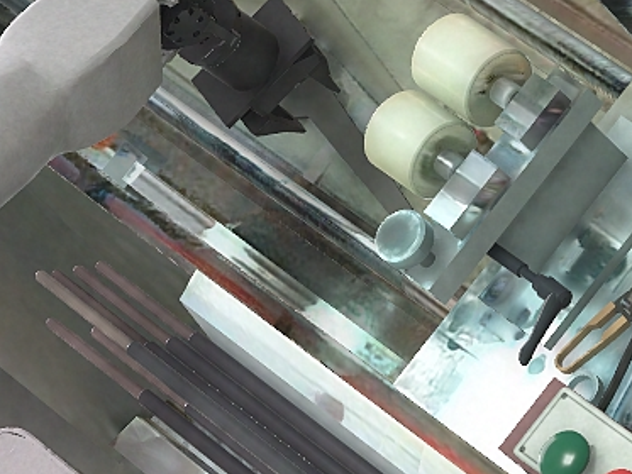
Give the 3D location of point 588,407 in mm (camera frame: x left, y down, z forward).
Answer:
(-206, 128, 3893)

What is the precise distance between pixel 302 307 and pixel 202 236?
5.50 inches

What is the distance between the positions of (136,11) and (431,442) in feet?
1.436

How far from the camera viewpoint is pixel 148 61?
13.486 feet

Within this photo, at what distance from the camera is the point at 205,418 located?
4.197 metres

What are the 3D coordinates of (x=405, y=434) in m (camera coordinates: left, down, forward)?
(-0.070, 0.153, 4.014)

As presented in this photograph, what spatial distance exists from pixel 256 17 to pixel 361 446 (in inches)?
16.04

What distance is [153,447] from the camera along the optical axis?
4.209 metres

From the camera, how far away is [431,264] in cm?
399.8

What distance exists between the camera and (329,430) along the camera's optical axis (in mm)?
4139

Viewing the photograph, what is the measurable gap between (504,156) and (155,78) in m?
0.308

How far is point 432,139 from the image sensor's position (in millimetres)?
3999

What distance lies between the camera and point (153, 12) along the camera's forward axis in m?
4.092

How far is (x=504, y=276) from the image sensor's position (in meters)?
4.100

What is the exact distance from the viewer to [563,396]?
391.0cm

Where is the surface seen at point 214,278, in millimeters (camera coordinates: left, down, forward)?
(87, 35, 4412)
